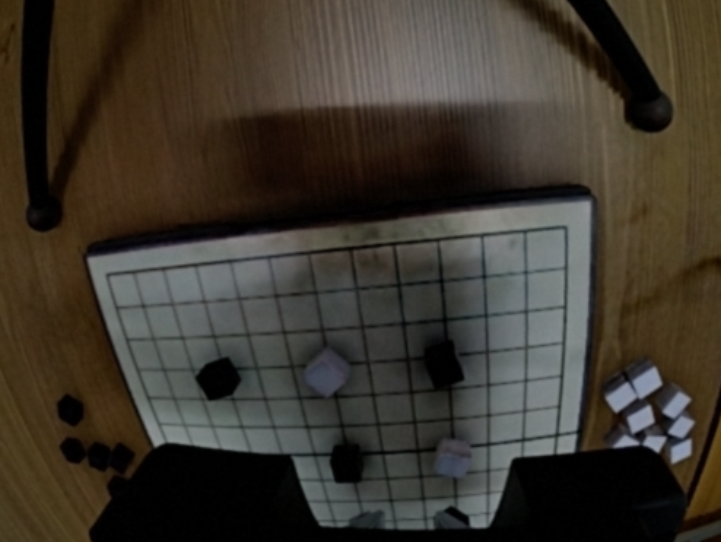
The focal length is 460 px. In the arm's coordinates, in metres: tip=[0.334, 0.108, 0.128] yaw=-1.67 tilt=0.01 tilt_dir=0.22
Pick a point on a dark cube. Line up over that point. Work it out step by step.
Dark cube: pixel (224, 384)
Where the gripper would land: (411, 464)
Offset right in the image: about -0.067 m
Offset up in the image: about 0.044 m
Image right, in the arm's axes = (cos(yaw), sin(yaw)) = (cos(-1.67), sin(-1.67)) = (-0.099, -0.995)
Image up, in the arm's axes = (-sin(yaw), cos(yaw)) = (0.995, -0.099)
Move = offset right * image right + offset up * image up = -0.067 * (-0.099, -0.995) + 0.044 * (0.995, -0.099) = (0.050, 0.062) m
Target = tip + move = (0.334, 0.108) + (0.050, 0.062) = (0.384, 0.170) m
Distance to move = sqrt(0.050^2 + 0.062^2) = 0.080 m
Lined up before the move (within 0.02 m)? 0.080 >= 0.02, so no
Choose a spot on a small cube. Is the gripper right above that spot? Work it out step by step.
Small cube: pixel (448, 452)
Where the gripper would land: (411, 464)
Offset right in the image: about 0.014 m
Offset up in the image: about 0.014 m
Image right, in the arm's axes = (cos(yaw), sin(yaw)) = (cos(-1.67), sin(-1.67)) = (-0.099, -0.995)
Image up, in the arm's axes = (-sin(yaw), cos(yaw)) = (0.995, -0.099)
Move = offset right * image right + offset up * image up = 0.014 * (-0.099, -0.995) + 0.014 * (0.995, -0.099) = (0.013, -0.015) m
Target = tip + move = (0.334, 0.108) + (0.013, -0.015) = (0.347, 0.093) m
Distance to move = sqrt(0.013^2 + (-0.015)^2) = 0.01985 m
Lined up (within 0.02 m)? 0.01985 < 0.02, so yes
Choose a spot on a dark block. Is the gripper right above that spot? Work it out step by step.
Dark block: pixel (343, 465)
Where the gripper would land: (411, 464)
Offset right in the image: about -0.025 m
Offset up in the image: about 0.009 m
Image right, in the arm's axes = (cos(yaw), sin(yaw)) = (cos(-1.67), sin(-1.67)) = (-0.099, -0.995)
Image up, in the arm's axes = (-sin(yaw), cos(yaw)) = (0.995, -0.099)
Move = offset right * image right + offset up * image up = -0.025 * (-0.099, -0.995) + 0.009 * (0.995, -0.099) = (0.011, 0.024) m
Target = tip + move = (0.334, 0.108) + (0.011, 0.024) = (0.345, 0.132) m
Distance to move = sqrt(0.011^2 + 0.024^2) = 0.026 m
Lined up (within 0.02 m)? 0.026 >= 0.02, so no
